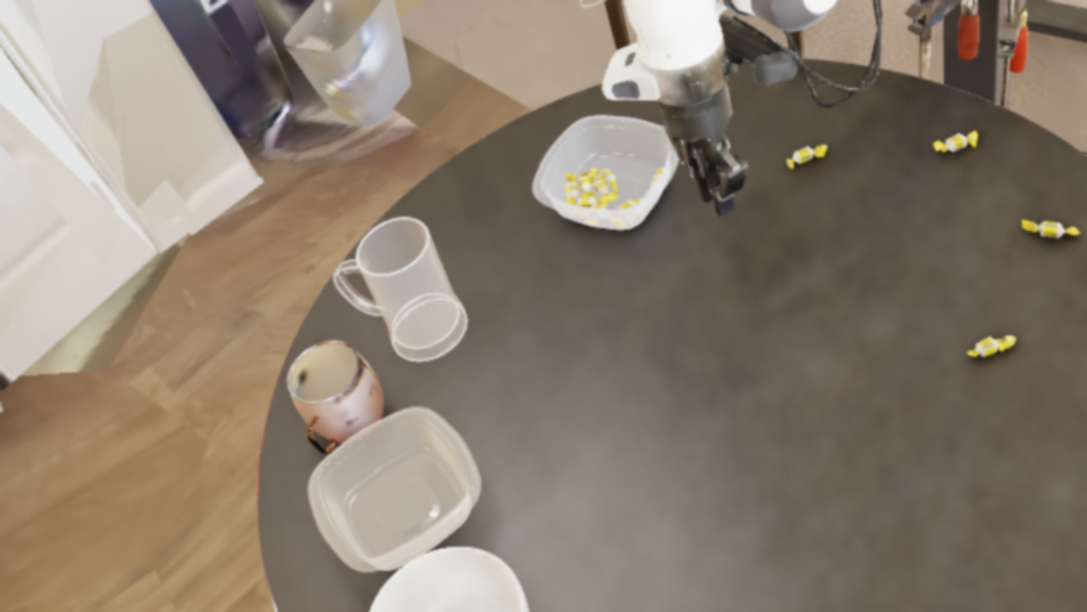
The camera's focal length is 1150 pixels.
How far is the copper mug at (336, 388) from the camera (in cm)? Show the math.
Real size ≈ 9.4 cm
Edge pixels: (300, 413), (370, 366)
Size in the image = √((370 − 300)² + (413 − 366)²) = 84 px
Distance from the camera = focal length × real size ÷ size in the image = 1150 × 9.4 ÷ 84 = 128.7 cm
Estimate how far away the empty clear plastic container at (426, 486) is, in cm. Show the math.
Real size ≈ 17.8 cm
Edge pixels: (324, 537), (465, 443)
Size in the image = √((465 − 324)² + (537 − 443)²) = 169 px
Distance from the camera = focal length × real size ÷ size in the image = 1150 × 17.8 ÷ 169 = 121.1 cm
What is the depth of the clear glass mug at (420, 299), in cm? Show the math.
Real size ≈ 17.1 cm
Edge pixels: (363, 239), (459, 340)
Size in the image = √((459 − 363)² + (340 − 239)²) = 139 px
Distance from the camera = focal length × real size ÷ size in the image = 1150 × 17.1 ÷ 139 = 141.5 cm
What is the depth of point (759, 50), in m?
1.20
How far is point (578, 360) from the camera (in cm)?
134.7
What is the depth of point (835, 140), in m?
1.46
